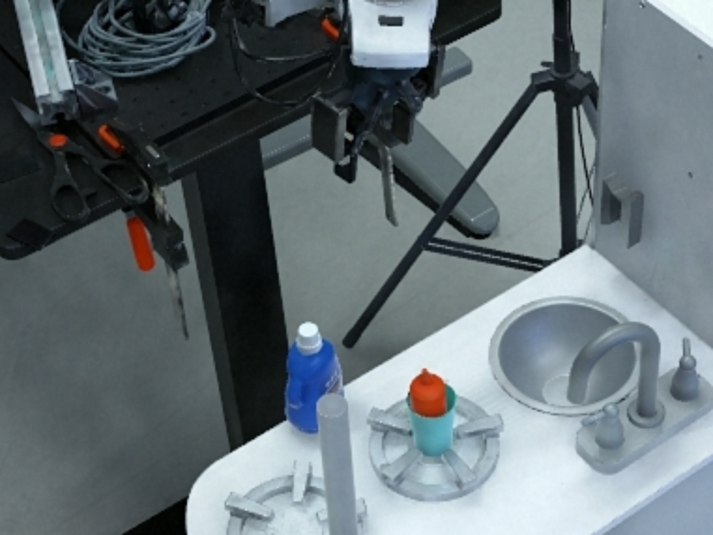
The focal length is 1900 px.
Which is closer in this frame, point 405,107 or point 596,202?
point 405,107

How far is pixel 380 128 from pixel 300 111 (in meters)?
0.096

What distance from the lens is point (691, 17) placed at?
5.818 ft

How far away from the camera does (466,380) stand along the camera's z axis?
1976mm

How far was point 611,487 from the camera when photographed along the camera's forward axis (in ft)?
6.138

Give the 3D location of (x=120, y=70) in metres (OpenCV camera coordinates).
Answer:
(-0.239, -0.200, 1.935)

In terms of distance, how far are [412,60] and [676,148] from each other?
0.421m

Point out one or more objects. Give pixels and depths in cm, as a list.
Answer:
- gray cable coil (130, 53): 194.0 cm
- blue detergent bottle (320, 369): 187.8 cm
- faucet spout (648, 410): 189.2 cm
- scissors (66, 148): 186.5 cm
- faucet handle (687, 382): 190.5 cm

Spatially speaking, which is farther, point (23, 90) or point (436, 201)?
point (436, 201)

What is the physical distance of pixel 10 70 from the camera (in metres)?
1.972

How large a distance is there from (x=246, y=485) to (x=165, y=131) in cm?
35.9

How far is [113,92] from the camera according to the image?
190.8 centimetres

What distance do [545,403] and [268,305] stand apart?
39.6cm

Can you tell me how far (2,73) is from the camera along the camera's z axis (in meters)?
1.968

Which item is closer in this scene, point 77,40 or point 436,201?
point 77,40

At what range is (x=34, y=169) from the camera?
1.861m

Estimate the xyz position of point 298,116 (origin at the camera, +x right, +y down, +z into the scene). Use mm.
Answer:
(-58, -152, 1913)

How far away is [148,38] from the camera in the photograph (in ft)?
6.342
